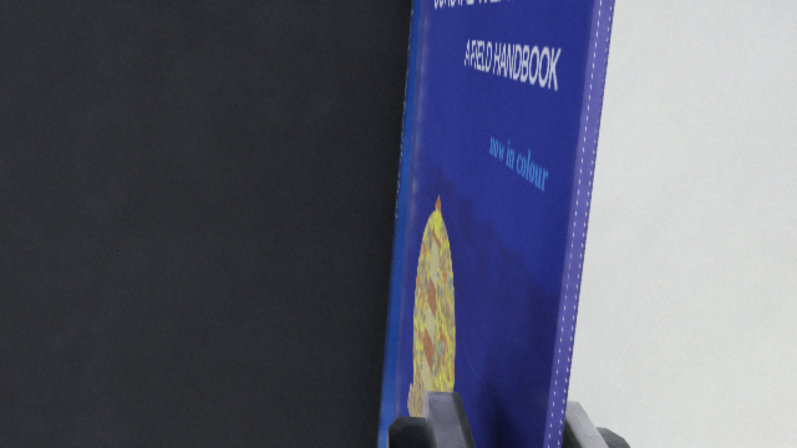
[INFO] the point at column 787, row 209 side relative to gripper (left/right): Right
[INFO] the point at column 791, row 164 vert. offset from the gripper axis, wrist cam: 32 mm up
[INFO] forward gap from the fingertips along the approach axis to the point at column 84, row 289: 186 mm
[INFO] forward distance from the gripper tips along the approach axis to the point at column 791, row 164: 149 mm
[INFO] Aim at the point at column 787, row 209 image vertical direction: Up
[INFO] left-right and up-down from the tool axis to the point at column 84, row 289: 136 mm left; 22 mm down
